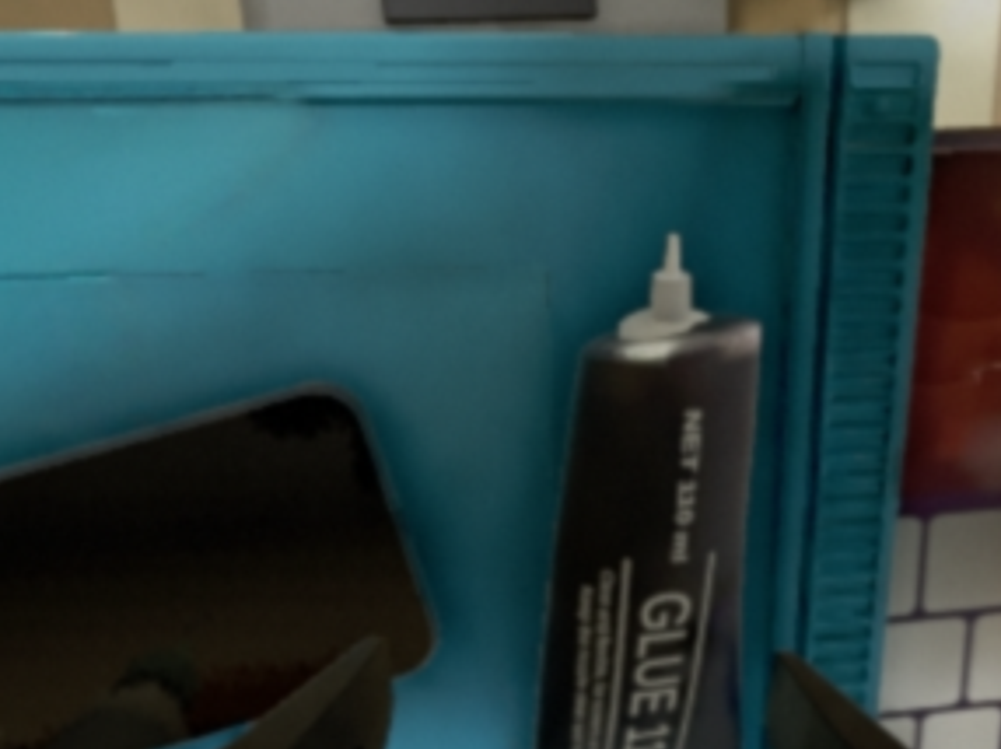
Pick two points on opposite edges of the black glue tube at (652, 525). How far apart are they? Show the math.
Physical size ≈ 4.1 cm
Opposite edges: (556, 521), (745, 529)
Apparent size = sqrt((745 - 556)^2 + (529 - 521)^2) = 189 px
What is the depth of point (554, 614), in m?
0.161
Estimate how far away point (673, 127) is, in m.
0.163
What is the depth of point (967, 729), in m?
0.214
